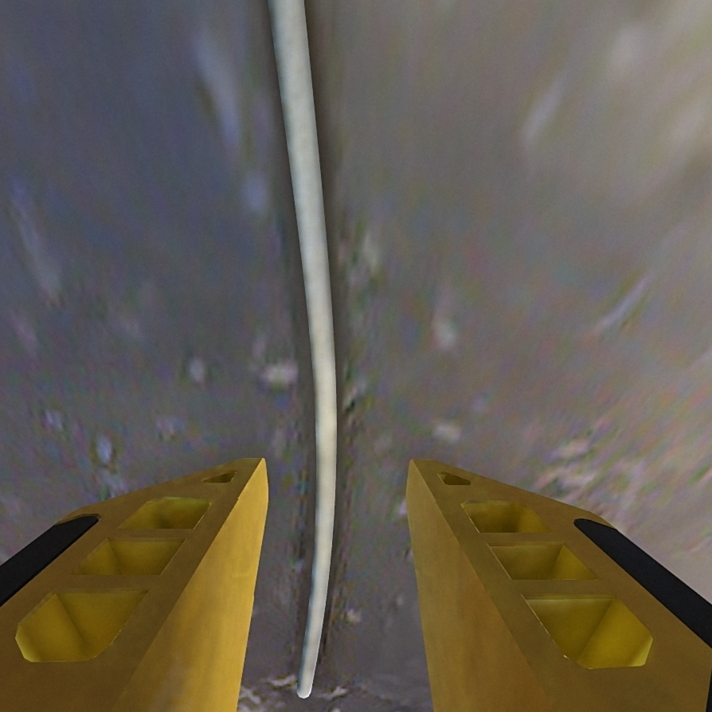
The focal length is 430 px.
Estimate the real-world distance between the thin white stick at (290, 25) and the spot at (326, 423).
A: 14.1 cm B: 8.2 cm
B

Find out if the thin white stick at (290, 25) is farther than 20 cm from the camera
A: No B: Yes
A

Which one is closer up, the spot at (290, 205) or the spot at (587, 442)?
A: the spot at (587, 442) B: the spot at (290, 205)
B

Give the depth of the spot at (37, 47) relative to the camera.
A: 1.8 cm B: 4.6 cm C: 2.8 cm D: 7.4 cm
D

